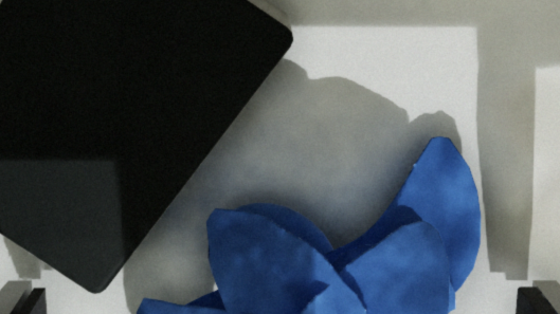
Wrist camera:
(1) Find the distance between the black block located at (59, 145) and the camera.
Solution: 135mm
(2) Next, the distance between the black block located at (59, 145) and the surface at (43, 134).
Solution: 3mm
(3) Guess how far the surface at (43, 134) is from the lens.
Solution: 134mm
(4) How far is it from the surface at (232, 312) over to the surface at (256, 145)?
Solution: 37mm
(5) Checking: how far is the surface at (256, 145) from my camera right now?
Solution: 162mm
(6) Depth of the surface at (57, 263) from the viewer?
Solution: 140mm
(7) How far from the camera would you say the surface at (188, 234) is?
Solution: 166mm
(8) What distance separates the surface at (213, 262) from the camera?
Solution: 136mm
